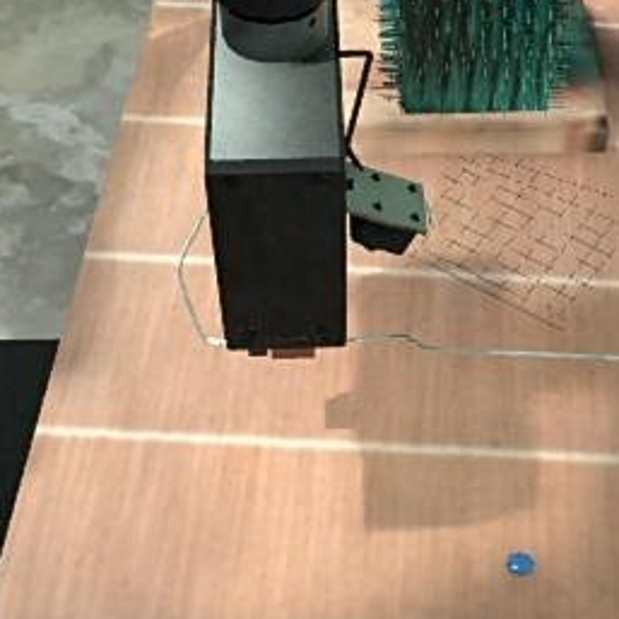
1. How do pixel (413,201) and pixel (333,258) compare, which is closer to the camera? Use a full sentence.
Of pixel (333,258) and pixel (413,201), the one nearer the lens is pixel (333,258).
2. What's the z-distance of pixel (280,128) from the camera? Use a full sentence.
The z-distance from the camera to pixel (280,128) is 40 cm.
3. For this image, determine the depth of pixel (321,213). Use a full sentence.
In camera coordinates, pixel (321,213) has a depth of 40 cm.
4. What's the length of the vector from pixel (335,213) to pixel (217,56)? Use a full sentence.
Measured in 3D, the distance from pixel (335,213) to pixel (217,56) is 7 cm.
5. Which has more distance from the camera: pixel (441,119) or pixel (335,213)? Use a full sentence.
From the camera's viewpoint, the farther of pixel (335,213) and pixel (441,119) is pixel (441,119).
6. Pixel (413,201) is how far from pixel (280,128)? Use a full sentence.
The Euclidean distance from pixel (280,128) to pixel (413,201) measures 11 cm.
